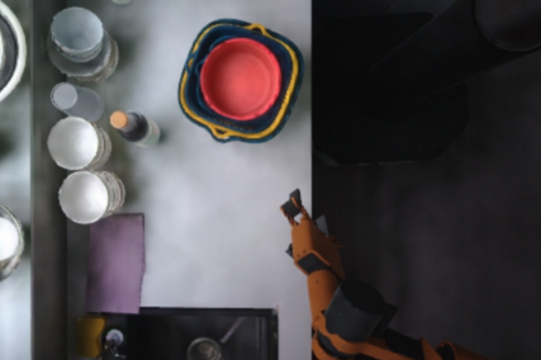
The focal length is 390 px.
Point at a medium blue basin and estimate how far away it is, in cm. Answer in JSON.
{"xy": [222, 29], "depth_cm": 85.1}
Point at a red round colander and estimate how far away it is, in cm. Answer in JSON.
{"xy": [238, 76], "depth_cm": 89.7}
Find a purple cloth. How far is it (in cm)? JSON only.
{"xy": [105, 279], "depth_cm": 97.4}
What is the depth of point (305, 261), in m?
0.593
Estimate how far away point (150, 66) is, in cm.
96.9
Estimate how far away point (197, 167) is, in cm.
96.6
